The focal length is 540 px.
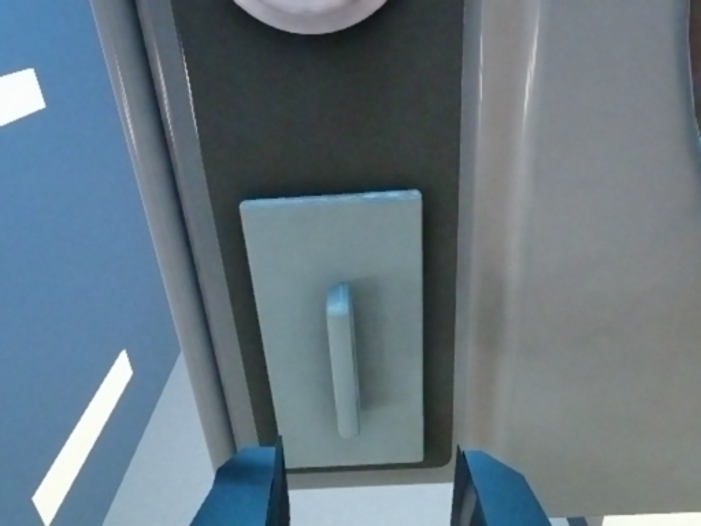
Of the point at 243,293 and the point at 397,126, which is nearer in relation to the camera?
the point at 397,126

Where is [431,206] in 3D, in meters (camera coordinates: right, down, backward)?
(0.023, -0.016, -0.152)

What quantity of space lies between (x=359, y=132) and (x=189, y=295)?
0.237 feet

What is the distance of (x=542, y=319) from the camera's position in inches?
5.95

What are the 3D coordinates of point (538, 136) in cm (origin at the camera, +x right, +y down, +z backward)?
(4.4, -3.0, -12.7)

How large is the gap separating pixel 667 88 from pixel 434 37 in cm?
5.4

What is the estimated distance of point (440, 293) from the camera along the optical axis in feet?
0.541

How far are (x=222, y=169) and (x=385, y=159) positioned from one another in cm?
4.4

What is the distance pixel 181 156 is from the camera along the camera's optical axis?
148 millimetres

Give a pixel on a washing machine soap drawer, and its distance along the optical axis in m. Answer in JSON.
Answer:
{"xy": [353, 251], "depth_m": 0.153}

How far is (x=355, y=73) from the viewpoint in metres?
0.135

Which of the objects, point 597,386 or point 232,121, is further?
point 597,386

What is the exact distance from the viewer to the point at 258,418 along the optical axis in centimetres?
18.8

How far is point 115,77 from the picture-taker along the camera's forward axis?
137mm

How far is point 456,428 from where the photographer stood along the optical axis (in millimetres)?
194

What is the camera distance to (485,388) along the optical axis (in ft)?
0.569

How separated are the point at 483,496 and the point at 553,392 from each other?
0.220 feet
